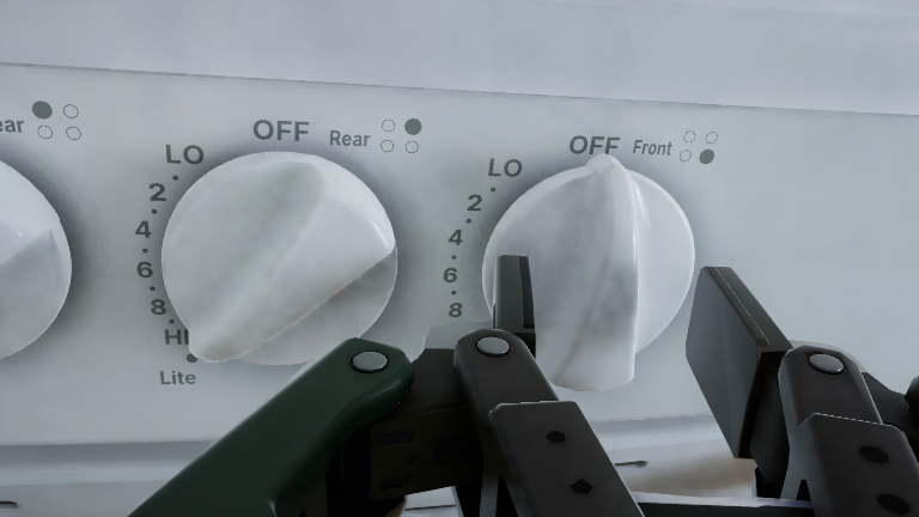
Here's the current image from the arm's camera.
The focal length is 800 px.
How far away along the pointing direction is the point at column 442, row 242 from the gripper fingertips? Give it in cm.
Approximately 2.4 cm

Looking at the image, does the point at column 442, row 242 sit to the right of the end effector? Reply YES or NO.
NO

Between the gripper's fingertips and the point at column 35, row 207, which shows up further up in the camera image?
The point at column 35, row 207

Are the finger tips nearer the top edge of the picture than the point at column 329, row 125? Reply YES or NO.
NO

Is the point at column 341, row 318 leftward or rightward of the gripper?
Left

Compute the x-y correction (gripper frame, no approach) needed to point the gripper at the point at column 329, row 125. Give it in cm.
6.0 cm left, 3.3 cm up

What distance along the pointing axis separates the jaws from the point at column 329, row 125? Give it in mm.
Approximately 17 mm

